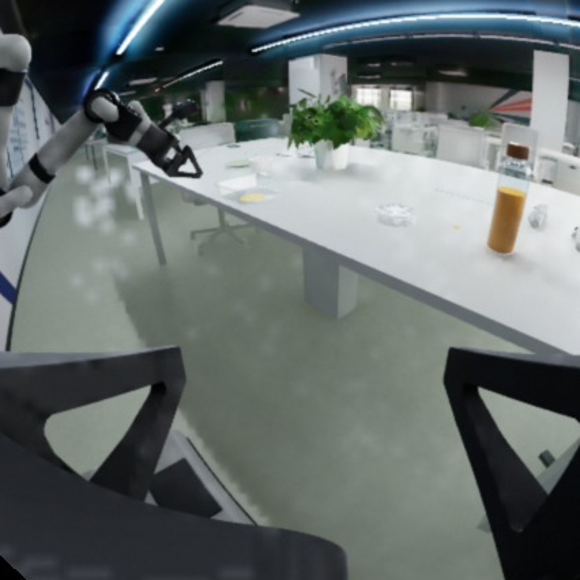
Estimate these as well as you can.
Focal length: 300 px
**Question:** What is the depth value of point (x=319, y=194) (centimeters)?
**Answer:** 87.8 centimeters

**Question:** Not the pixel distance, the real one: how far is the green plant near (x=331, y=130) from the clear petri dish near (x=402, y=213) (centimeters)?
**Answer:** 48.9 centimeters

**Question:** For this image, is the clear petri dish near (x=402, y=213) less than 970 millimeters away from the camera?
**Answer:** Yes

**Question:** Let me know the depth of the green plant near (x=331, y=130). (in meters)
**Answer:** 0.944 meters

